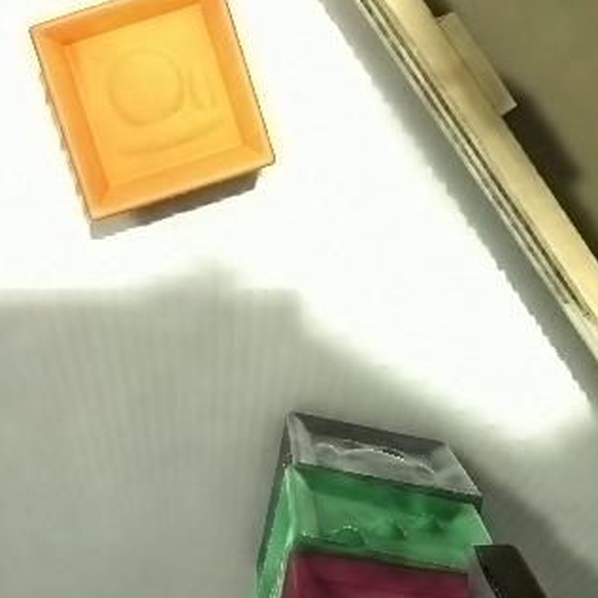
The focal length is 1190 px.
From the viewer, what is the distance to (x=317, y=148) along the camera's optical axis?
0.374 m

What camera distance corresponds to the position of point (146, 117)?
1.046 feet

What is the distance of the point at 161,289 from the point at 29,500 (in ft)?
0.273

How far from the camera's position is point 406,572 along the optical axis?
281 mm

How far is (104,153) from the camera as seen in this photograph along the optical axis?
32.0 cm

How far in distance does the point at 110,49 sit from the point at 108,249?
0.080m

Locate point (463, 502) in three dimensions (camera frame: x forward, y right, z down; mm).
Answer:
(339, 46, 57)

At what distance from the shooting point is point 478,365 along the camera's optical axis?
38.9 centimetres

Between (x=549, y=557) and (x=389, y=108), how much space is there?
6.20 inches

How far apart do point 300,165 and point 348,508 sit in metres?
0.112

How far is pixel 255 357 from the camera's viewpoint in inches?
15.16

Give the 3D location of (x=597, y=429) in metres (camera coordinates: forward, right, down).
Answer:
(0.395, 0.097, 0.042)

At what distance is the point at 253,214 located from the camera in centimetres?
37.7

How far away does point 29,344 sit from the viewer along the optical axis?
14.99 inches
